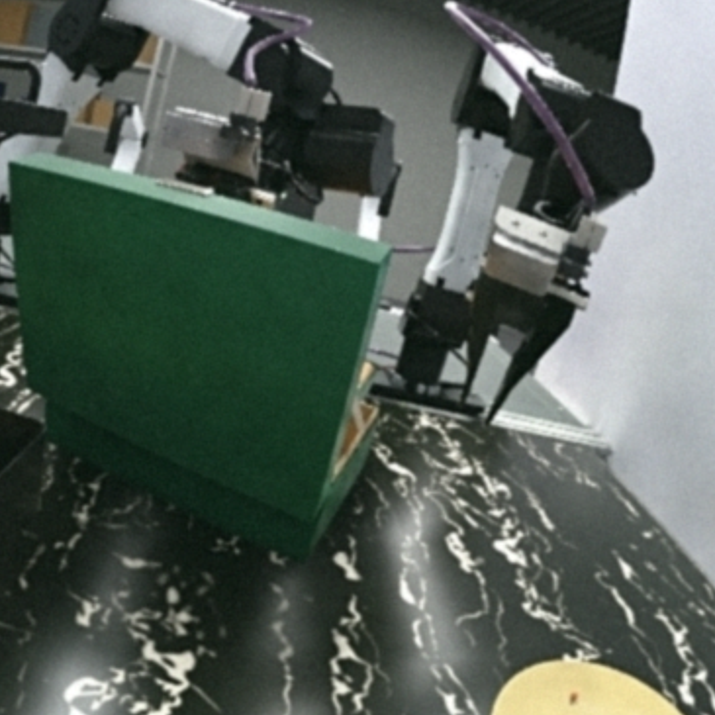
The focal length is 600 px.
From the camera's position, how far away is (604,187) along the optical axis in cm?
36.0

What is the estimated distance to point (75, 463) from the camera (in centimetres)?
41.1

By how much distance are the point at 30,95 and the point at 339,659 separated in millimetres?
345

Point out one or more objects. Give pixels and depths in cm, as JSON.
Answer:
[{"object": "green jewelry box", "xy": [218, 361], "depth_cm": 31.5}]

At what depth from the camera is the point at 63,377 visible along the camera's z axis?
0.365 m

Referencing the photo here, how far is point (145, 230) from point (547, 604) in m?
0.384

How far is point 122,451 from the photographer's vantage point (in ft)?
1.330

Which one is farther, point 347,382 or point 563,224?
point 563,224

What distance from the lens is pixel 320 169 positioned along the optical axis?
1.516 feet

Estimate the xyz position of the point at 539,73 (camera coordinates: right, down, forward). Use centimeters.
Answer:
(16.1, -23.4, 45.3)

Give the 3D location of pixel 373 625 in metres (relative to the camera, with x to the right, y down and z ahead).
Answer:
(0.014, 0.167, 0.350)

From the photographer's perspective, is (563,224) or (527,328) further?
(527,328)

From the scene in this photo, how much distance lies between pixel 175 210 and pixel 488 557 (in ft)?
1.179

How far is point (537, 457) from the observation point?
709 millimetres

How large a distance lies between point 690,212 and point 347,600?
2.290 ft

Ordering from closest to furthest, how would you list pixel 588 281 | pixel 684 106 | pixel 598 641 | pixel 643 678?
1. pixel 643 678
2. pixel 598 641
3. pixel 684 106
4. pixel 588 281

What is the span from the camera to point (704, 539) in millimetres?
600

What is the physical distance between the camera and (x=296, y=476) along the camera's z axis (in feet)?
1.108
